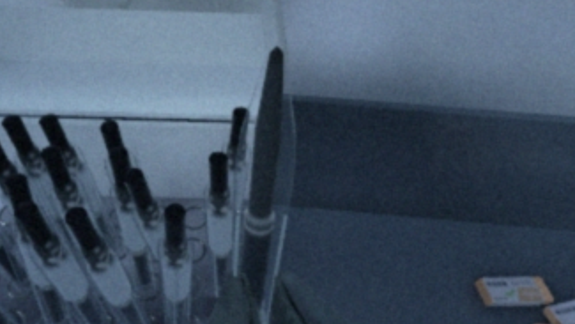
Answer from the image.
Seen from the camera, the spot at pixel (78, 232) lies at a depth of 88 mm.
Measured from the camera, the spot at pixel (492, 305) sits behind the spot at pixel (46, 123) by 275 mm.
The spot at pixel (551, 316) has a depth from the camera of 380 mm.
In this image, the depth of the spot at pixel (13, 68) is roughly 161 mm.
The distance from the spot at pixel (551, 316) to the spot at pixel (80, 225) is 406 mm.
